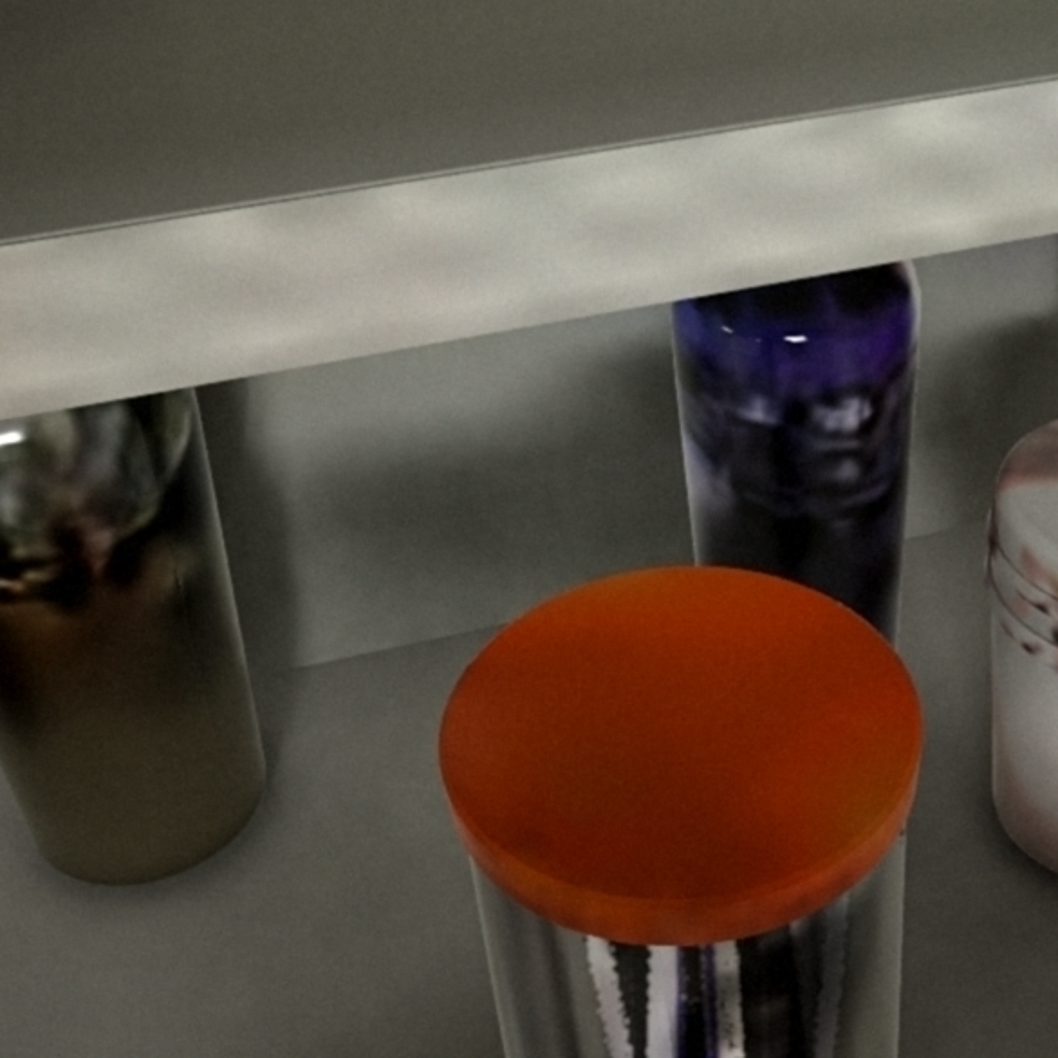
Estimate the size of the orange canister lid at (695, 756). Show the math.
Physical size ≈ 7.4 cm
Endpoints: (439, 756), (920, 756)
Size in pixels = 920 − 439 = 481 px
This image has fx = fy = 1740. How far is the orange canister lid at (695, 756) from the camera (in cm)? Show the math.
Distance from the camera = focal length × physical size ÷ size in pixels = 1740 × 7.4 ÷ 481 = 26.8 cm
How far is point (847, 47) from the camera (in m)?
0.18
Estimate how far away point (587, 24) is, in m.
0.19
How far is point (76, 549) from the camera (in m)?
0.36
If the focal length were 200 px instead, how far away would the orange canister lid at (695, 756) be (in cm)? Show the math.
Distance from the camera = focal length × physical size ÷ size in pixels = 200 × 7.4 ÷ 481 = 3.1 cm
